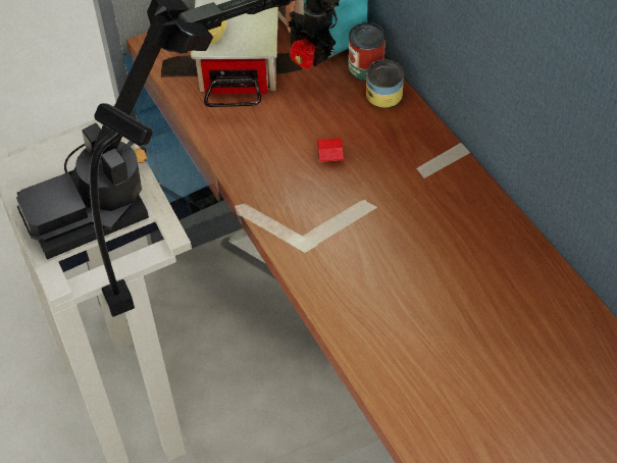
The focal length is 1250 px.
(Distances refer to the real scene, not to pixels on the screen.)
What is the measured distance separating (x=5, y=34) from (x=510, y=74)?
1.870 m

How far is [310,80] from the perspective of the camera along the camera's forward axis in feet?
7.469

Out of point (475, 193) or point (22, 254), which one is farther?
point (22, 254)

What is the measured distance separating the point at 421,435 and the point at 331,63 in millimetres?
758

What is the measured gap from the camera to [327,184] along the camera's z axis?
2.142 meters

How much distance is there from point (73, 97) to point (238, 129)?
115.3 centimetres

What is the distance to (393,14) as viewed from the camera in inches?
86.34

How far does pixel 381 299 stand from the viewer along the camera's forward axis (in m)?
2.009

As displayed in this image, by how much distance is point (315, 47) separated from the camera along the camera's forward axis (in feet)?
7.039

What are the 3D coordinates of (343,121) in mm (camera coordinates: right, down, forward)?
(62, -195, 2219)

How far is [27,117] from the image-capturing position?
3211mm

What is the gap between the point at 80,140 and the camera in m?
2.193

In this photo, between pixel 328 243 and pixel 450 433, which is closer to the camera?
pixel 450 433

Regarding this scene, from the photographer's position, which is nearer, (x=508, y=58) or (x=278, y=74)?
(x=508, y=58)

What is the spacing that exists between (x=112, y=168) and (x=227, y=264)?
3.220ft

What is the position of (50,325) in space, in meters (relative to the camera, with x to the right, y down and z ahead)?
(-0.541, 0.198, 2.609)

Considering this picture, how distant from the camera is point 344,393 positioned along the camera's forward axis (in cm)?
274.5

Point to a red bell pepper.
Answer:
(300,53)
